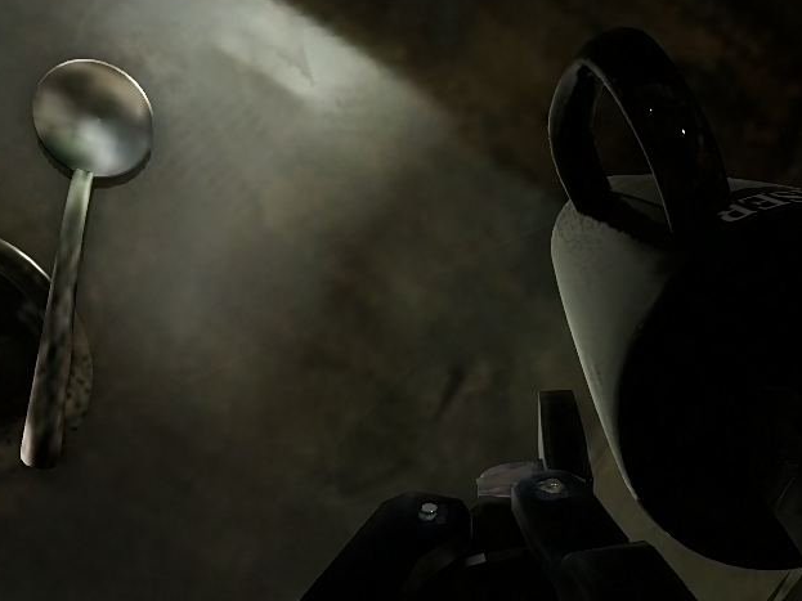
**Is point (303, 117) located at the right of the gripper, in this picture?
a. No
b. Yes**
a

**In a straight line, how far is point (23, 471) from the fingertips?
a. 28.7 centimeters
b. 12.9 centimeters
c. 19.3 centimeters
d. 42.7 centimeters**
a

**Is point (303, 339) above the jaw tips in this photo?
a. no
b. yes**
b

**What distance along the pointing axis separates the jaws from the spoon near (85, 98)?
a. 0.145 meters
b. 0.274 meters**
a

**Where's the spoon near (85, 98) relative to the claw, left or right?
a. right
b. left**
b

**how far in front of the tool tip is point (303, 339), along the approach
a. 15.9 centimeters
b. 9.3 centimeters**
a

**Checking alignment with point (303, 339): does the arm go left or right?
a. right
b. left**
b

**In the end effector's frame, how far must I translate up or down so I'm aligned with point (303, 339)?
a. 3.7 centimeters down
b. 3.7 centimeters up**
a

